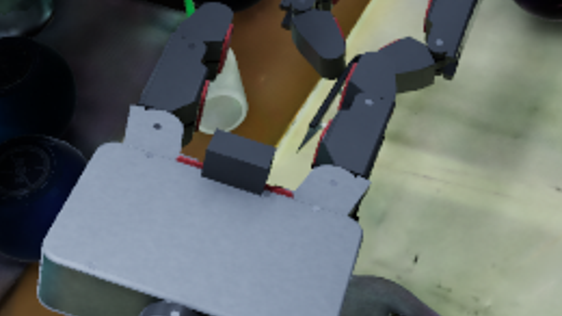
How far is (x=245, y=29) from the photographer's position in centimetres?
148.1

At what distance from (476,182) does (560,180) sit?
8.3 centimetres

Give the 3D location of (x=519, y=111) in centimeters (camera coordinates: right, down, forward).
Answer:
(25.1, -4.9, 135.8)

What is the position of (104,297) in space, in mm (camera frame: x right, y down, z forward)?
(-102, 81, 733)

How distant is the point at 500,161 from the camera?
4.339 ft

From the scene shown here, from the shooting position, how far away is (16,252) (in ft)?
4.173

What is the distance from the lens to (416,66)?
3.578 ft

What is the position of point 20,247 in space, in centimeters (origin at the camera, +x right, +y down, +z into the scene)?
(-26.1, 9.0, 126.4)

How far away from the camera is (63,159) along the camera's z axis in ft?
4.175

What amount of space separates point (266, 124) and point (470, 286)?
0.295 metres

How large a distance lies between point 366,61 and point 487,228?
0.394m

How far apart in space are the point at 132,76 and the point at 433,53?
0.462 metres

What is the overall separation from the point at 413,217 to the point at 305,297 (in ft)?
1.864

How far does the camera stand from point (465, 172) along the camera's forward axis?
1.321 meters

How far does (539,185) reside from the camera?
4.255ft

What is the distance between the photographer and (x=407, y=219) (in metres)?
1.295

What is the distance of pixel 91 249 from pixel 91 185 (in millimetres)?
55

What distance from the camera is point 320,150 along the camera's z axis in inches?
33.82
